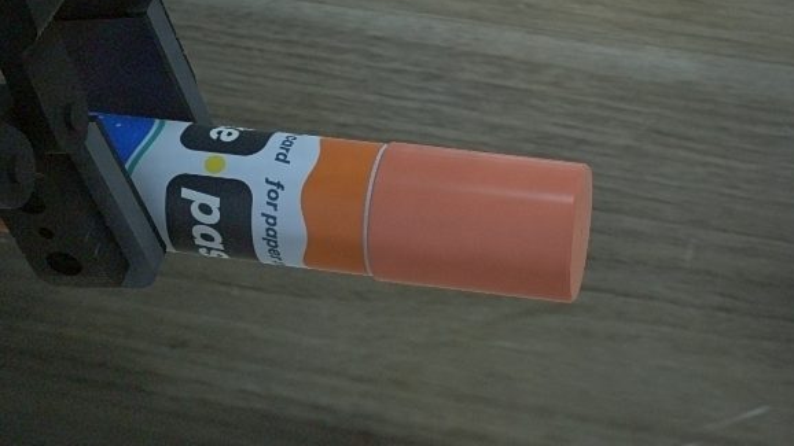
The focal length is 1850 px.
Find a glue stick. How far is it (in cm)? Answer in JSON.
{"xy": [220, 213], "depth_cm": 32.6}
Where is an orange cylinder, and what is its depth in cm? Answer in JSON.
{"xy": [496, 206], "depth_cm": 31.6}
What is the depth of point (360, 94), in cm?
45.6
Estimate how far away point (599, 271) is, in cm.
40.9
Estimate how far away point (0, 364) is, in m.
0.405
